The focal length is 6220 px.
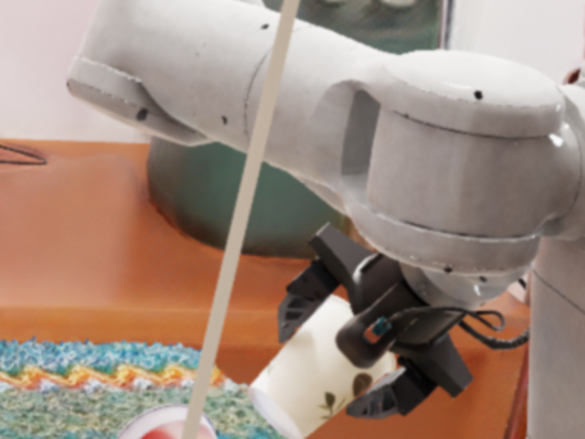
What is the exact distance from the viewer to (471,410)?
19.705ft

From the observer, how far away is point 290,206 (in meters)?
5.947

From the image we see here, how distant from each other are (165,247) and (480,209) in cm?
215.4

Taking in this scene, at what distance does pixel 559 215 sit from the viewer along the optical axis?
3.856 metres

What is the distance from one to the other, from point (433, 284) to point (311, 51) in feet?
1.314

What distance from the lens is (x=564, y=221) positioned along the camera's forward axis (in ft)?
12.664

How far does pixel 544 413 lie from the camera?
3.961 meters

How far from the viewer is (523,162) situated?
3801 mm

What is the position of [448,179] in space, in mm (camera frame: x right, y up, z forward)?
(95, 25, 3792)

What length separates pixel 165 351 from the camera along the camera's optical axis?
477.3cm

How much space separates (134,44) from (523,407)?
2.185 m

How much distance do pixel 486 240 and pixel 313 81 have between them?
16.3 cm

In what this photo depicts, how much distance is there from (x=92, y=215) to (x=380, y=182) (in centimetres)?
216.8

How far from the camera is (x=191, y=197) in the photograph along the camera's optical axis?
5.954 metres

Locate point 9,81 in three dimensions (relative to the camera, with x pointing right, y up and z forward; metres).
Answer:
(-0.278, 0.136, 6.123)

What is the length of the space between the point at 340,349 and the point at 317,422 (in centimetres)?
12.8

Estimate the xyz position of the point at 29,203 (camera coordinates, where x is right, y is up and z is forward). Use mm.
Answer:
(-252, 15, 5969)

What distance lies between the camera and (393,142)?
3809 mm
